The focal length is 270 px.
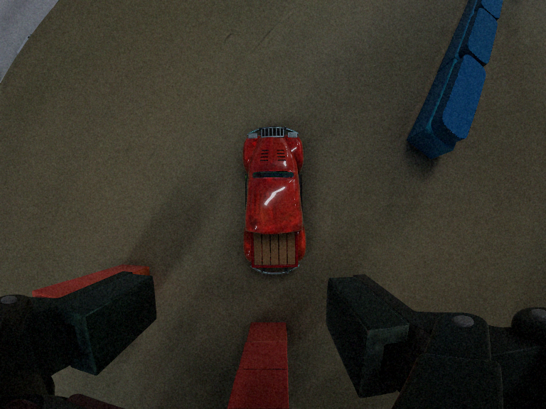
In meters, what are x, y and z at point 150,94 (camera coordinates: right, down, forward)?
(-0.122, -0.110, 0.234)

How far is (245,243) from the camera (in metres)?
0.203

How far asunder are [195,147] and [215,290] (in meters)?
0.129

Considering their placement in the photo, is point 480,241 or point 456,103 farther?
point 480,241

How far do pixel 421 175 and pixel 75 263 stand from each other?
361 millimetres

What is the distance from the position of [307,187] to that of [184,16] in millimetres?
233

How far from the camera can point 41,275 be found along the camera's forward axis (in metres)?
0.228

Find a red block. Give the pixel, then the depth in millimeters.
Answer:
[271,331], 201 millimeters

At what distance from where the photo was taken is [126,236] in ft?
0.748

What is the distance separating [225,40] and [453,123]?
22.5cm

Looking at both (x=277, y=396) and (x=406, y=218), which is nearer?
(x=277, y=396)

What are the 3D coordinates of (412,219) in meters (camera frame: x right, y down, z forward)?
(0.128, 0.013, 0.225)

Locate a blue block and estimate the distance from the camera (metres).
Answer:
(453, 92), 0.172 metres

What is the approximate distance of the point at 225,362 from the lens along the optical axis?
0.727 ft

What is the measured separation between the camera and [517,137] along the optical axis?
22.6 centimetres

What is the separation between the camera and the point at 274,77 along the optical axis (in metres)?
0.232

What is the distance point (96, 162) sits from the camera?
0.761 ft

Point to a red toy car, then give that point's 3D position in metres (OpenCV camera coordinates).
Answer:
(267,206), at (-0.004, 0.001, 0.184)

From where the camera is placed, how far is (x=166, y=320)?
0.735ft

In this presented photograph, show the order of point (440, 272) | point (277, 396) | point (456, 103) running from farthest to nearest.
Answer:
point (440, 272) > point (456, 103) > point (277, 396)
